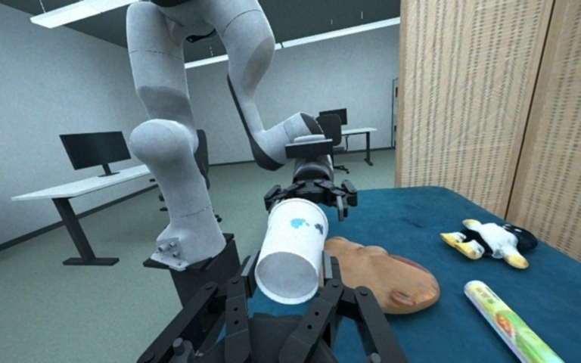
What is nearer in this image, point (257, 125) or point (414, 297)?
point (414, 297)

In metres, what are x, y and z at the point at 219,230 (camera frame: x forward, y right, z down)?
(0.610, -0.223, 0.152)

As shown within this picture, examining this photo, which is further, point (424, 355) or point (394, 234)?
point (394, 234)

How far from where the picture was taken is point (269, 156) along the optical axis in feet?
1.539

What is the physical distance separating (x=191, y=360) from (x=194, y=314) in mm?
22

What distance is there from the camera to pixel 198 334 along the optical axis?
0.128 meters

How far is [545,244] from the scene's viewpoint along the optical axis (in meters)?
0.463

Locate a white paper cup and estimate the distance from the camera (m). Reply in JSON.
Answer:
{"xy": [288, 246], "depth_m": 0.157}

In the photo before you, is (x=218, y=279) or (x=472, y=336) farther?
(x=218, y=279)

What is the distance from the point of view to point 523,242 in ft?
1.409

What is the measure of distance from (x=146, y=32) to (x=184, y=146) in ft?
0.797

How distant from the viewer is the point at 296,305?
0.390 metres

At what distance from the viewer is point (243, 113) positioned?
0.467 meters

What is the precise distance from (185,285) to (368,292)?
620 millimetres

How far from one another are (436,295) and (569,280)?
283mm

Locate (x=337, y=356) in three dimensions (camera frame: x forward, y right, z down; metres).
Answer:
(0.298, 0.071, 0.267)

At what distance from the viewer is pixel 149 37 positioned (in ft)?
1.360

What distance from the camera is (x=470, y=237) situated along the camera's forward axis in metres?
0.462
